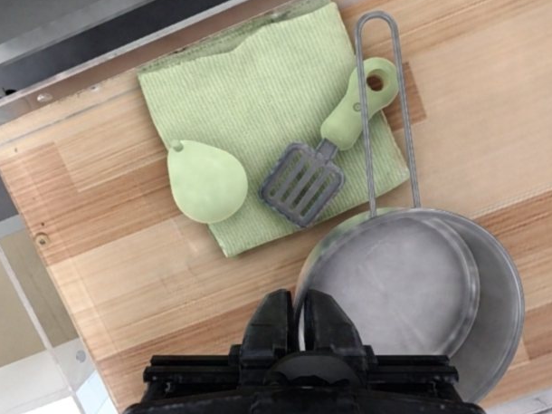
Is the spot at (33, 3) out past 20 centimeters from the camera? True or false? True
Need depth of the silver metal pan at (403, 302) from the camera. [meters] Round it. 0.19 meters
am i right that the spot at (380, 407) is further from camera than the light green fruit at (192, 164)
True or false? False
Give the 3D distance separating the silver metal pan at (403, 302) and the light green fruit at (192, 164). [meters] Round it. 0.12 meters
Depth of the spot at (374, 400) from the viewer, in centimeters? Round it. 11 centimeters
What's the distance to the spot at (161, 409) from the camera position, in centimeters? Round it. 11 centimeters
